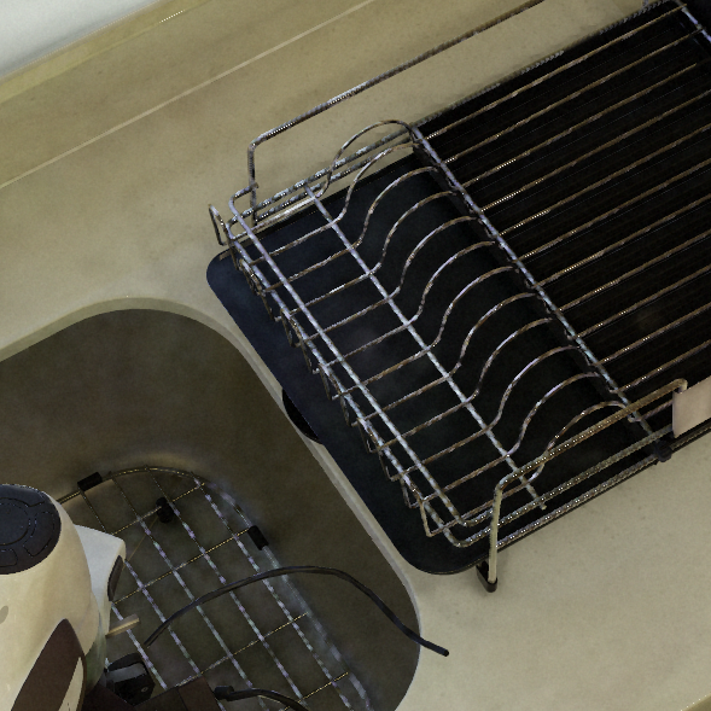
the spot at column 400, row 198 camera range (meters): 2.22
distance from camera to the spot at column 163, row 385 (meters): 2.35
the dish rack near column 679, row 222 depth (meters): 2.19
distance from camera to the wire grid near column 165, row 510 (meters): 2.40
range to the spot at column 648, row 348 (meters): 2.14
